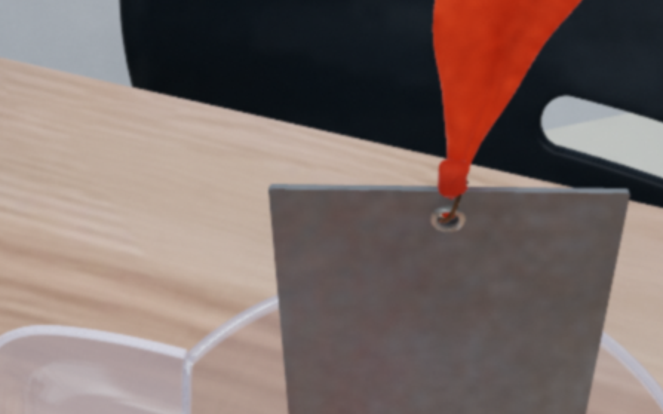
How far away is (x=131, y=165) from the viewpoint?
0.375 metres

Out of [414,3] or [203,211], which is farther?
[414,3]

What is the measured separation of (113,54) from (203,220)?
0.892m

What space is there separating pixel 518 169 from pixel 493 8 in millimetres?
364

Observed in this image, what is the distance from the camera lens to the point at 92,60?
3.998 ft

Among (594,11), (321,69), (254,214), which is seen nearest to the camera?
(254,214)

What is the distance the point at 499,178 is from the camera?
0.367m

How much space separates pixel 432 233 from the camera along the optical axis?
0.506ft

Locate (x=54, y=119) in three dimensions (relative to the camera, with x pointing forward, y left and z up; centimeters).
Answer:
(39.0, 8.5, 2.7)

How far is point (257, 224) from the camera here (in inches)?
14.03

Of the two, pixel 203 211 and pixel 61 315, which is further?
pixel 203 211

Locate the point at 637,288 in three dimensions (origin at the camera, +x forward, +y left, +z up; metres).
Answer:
(0.336, -0.083, -0.022)

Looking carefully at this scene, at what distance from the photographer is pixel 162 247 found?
0.351 m

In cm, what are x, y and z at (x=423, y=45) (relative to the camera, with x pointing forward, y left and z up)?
(48.8, -3.6, 6.3)

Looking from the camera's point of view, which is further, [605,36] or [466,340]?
[605,36]

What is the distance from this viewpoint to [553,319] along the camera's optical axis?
0.540 feet

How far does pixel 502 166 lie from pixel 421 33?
0.062 m

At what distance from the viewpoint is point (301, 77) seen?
1.651 ft

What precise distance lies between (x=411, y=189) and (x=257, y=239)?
8.10 inches

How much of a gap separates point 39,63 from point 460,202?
43.41 inches

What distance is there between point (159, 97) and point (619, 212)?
0.264 metres

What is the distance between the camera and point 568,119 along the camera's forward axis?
57.18 inches

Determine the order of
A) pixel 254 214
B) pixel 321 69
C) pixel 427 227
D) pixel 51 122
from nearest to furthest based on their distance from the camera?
pixel 427 227
pixel 254 214
pixel 51 122
pixel 321 69
